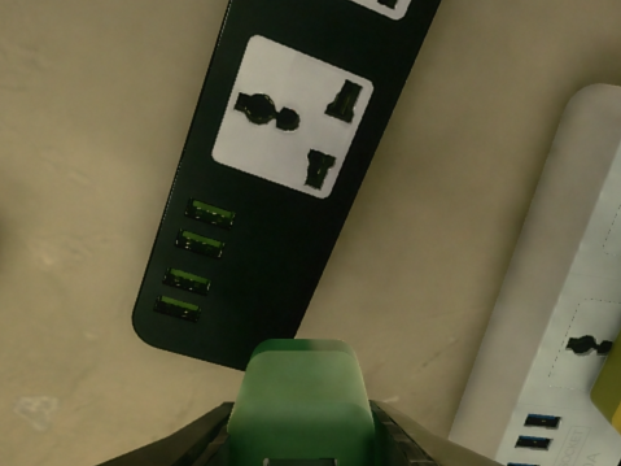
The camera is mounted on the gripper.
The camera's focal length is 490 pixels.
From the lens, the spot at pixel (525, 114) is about 16cm away.
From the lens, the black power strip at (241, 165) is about 13cm away.
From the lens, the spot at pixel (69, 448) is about 20cm away.
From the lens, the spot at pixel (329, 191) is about 13cm away.
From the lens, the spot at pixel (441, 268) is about 18cm away.
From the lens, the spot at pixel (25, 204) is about 16cm away.
